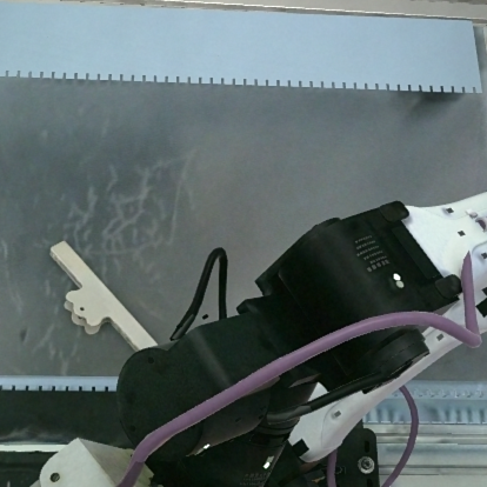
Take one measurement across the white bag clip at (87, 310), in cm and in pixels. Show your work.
True span ≈ 4.6 cm
Opposite edges: (74, 322), (109, 291)
Span in pixels = √((109 − 74)² + (322 − 291)²) = 47 px
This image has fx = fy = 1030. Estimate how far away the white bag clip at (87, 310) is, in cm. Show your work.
Depth = focal length × true span ÷ span in pixels = 1030 × 4.6 ÷ 47 = 100.8 cm
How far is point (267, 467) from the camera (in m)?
0.59
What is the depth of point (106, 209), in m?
1.06
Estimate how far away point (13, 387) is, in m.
0.99
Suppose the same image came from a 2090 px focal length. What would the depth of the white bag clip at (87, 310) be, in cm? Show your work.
Depth = focal length × true span ÷ span in pixels = 2090 × 4.6 ÷ 47 = 204.6 cm
